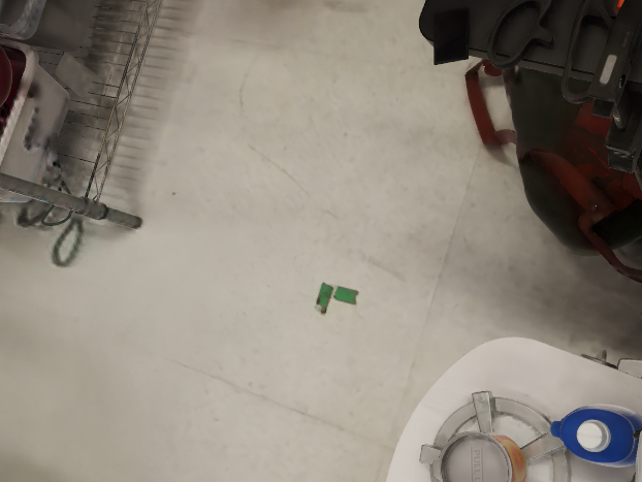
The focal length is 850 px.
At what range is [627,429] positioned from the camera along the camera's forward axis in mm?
659

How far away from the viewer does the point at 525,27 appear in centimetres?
59.3

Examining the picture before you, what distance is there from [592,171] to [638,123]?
456mm

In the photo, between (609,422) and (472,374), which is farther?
(472,374)

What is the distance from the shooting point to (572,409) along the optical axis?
0.768 m

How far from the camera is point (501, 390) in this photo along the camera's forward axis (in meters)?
0.802

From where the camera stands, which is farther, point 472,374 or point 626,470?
point 472,374

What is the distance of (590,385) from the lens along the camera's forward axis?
2.510 feet

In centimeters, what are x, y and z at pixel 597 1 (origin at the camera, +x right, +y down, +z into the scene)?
(18.4, -16.0, 56.2)

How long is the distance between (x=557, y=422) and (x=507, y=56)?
0.999 feet

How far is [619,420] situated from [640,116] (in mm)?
240

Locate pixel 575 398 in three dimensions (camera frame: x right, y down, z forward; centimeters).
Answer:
(23.3, 14.5, 76.9)

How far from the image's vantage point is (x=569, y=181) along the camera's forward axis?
3.376 ft

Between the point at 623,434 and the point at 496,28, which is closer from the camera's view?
the point at 496,28

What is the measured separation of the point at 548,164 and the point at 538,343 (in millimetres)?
340

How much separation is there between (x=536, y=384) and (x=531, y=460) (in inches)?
2.81

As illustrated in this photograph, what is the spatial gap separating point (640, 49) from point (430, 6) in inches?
6.22

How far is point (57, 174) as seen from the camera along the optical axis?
5.118 ft

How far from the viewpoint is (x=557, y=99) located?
45.65 inches

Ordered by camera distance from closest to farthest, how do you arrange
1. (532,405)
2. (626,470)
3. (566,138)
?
(626,470) < (532,405) < (566,138)

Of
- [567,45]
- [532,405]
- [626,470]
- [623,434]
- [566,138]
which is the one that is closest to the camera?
[567,45]

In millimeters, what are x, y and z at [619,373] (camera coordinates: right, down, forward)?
(269, 119, 756)

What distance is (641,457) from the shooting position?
1.639ft
